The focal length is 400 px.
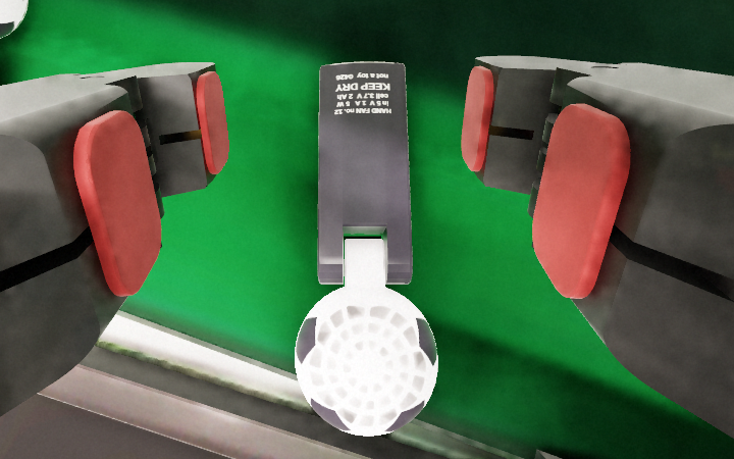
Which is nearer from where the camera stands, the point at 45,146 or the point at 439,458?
the point at 45,146

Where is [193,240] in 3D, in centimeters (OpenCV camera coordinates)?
(-10.1, 0.6, 22.2)

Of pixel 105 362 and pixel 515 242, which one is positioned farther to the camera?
pixel 515 242

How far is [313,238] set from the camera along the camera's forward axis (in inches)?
8.89

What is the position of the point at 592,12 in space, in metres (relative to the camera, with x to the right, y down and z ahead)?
(0.129, -0.126, 0.242)

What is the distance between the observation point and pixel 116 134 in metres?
0.070

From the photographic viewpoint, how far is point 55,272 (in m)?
0.058

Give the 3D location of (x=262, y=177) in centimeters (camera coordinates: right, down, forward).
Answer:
(-6.2, -3.0, 22.6)

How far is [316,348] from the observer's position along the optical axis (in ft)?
0.551

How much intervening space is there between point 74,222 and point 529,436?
0.235 metres

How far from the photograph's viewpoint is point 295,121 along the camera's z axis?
0.752 ft

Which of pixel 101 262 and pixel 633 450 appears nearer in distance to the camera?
pixel 101 262

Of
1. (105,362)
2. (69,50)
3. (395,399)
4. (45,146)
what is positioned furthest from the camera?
(69,50)

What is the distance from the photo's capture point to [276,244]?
225 mm

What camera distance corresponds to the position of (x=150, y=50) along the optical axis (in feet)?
0.747

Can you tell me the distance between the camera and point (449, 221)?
0.755ft

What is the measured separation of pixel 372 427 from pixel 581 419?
124mm

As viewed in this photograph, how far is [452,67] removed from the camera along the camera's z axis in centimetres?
23.6

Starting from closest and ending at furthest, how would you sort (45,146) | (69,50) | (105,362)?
1. (45,146)
2. (105,362)
3. (69,50)

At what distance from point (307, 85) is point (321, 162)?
67 mm

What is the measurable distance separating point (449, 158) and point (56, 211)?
0.664ft

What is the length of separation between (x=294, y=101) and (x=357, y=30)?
0.057 m

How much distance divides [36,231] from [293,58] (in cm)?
20.5
